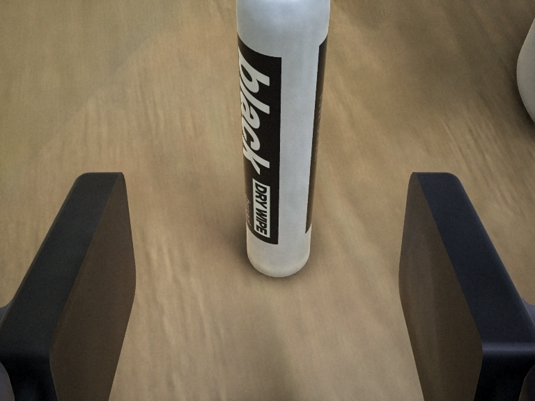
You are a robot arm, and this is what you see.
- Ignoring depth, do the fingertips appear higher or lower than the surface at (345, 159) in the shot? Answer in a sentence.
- The fingertips are lower in the shot.
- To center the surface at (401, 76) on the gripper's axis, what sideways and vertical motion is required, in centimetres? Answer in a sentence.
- The in-plane displacement from the gripper axis to the surface at (401, 76) amounts to 4.8 cm right and 2.0 cm down.
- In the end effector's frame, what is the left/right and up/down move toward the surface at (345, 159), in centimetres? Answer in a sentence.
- To center the surface at (345, 159) on the tool axis, the gripper moves 2.5 cm right and 3.7 cm down.
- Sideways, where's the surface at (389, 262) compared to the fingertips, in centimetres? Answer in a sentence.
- The TCP must translate sideways to align with the surface at (389, 262), by 3.6 cm right.
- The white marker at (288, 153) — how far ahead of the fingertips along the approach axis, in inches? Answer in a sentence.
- In the pointing direction, the distance still to close between the jaws and the white marker at (288, 153) is 1.5 in.
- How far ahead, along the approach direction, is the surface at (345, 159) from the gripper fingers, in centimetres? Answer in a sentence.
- The forward offset of the surface at (345, 159) from the gripper's fingertips along the gripper's pointing direction is 9.9 cm.
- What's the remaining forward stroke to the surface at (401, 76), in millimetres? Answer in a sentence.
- The gripper's remaining advance to be level with the surface at (401, 76) is 133 mm.
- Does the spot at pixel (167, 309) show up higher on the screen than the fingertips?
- No.
